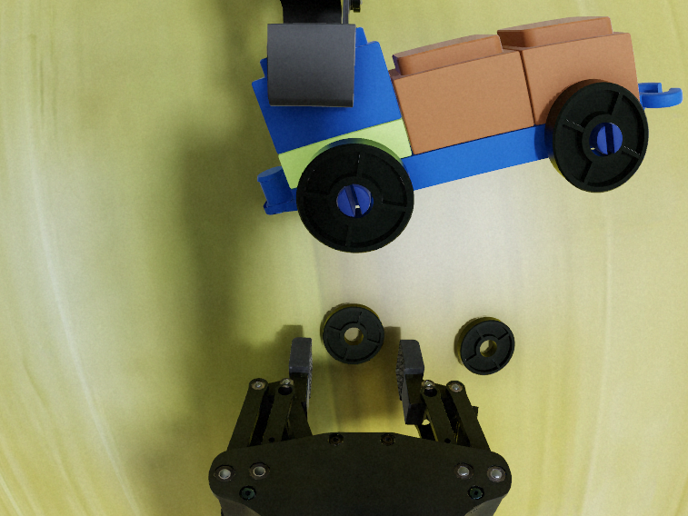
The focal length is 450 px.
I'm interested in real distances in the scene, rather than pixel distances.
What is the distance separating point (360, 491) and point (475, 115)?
0.335 ft

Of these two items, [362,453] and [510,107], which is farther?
[362,453]

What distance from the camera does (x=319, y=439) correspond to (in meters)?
0.13

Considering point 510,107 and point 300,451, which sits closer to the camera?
point 510,107

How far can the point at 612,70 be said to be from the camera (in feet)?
0.29

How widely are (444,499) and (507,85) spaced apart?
10.8 centimetres

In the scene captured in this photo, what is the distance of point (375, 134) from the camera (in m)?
0.10

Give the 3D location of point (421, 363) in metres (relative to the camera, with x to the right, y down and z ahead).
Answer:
(0.030, 0.041, 0.168)

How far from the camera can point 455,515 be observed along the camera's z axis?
0.11m

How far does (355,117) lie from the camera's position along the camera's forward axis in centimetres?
9.8

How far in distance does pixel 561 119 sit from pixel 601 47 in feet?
0.07

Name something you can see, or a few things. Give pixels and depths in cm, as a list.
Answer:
- wheel [335, 346]: 19.5 cm

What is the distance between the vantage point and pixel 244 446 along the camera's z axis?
0.13 m

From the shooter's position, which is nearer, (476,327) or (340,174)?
(340,174)

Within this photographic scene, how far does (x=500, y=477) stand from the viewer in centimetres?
11.7

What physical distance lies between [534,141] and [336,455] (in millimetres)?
102

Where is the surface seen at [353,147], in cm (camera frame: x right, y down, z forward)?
(0.2, -2.4, 9.4)

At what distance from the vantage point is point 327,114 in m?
0.10
